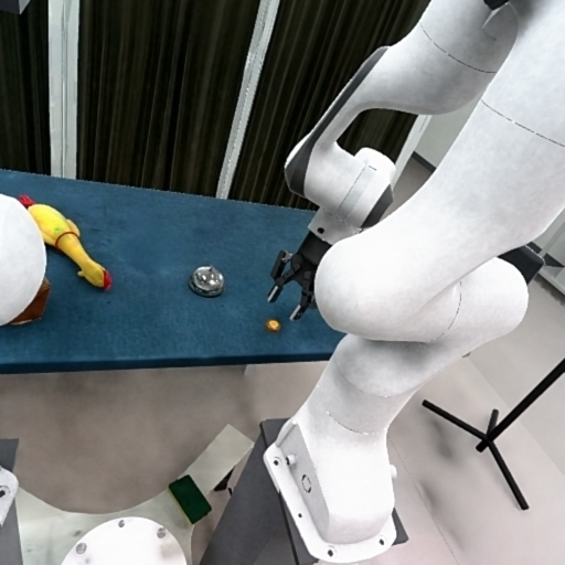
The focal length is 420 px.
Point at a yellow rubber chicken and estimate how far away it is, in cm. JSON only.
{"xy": [54, 234], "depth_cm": 81.8}
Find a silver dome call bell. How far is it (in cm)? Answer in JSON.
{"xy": [202, 281], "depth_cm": 86.4}
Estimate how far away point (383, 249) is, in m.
0.391
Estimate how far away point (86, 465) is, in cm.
123.3
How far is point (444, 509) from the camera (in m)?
1.480
